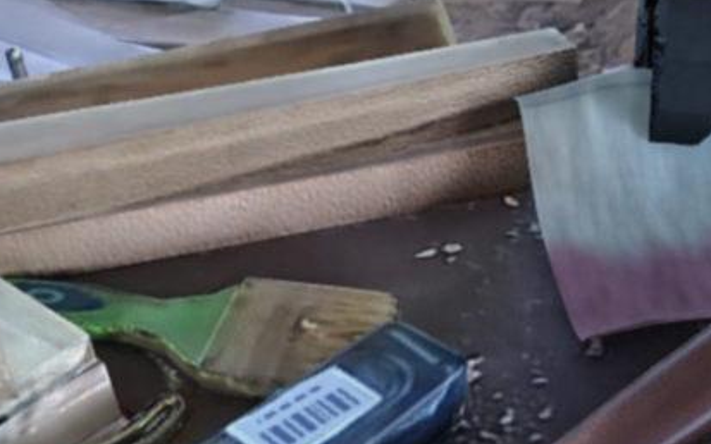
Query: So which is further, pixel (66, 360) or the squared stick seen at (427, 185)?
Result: The squared stick seen at (427, 185)
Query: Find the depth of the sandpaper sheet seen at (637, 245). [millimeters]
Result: 511 millimetres
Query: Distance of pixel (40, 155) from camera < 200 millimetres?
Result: No
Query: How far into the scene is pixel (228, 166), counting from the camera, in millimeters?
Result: 530 millimetres
